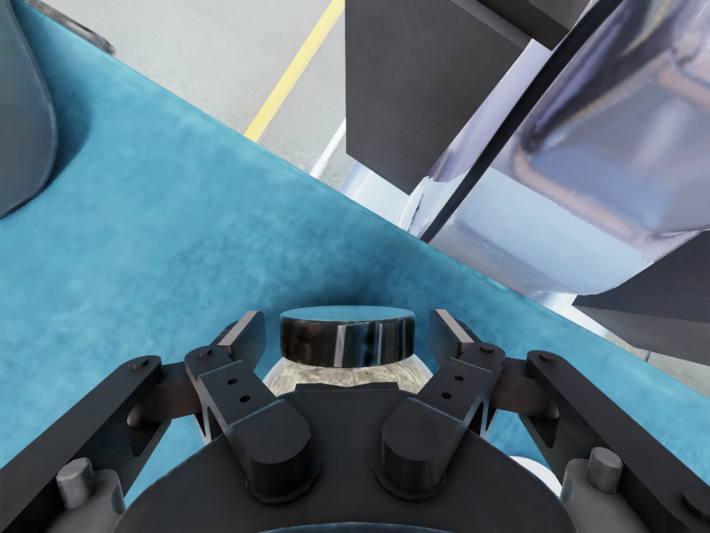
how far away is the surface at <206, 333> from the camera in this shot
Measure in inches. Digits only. 6.5
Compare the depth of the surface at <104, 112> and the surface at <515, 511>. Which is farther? surface at <104, 112>
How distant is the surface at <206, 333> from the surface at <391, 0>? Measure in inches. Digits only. 10.4
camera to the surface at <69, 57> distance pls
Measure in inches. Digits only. 6.7
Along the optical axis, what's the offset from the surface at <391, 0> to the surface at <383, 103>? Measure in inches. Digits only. 4.4
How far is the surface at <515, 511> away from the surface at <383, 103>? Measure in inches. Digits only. 13.8
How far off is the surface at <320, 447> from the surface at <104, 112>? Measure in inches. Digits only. 8.8
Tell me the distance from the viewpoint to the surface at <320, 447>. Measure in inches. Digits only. 2.4
